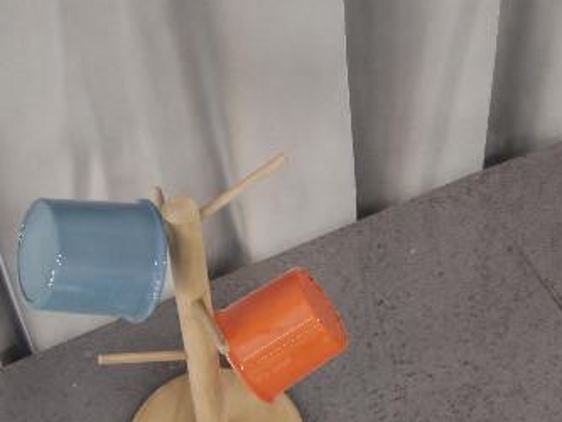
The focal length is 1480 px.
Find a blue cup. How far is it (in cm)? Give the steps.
Location: (115, 279)
Endpoints: (15, 259), (167, 259)
Size in pixels = 167 − 15 = 152 px
Physical size ≈ 9.4 cm
Depth = focal length × physical size ÷ size in pixels = 1480 × 9.4 ÷ 152 = 91.5 cm
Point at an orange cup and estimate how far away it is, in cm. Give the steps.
Location: (297, 330)
Endpoints: (253, 292), (308, 374)
Size in pixels = √((308 − 253)² + (374 − 292)²) = 99 px
Physical size ≈ 6.6 cm
Depth = focal length × physical size ÷ size in pixels = 1480 × 6.6 ÷ 99 = 98.7 cm
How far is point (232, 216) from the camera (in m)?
1.204
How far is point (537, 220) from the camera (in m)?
1.218
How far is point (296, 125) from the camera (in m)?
1.051
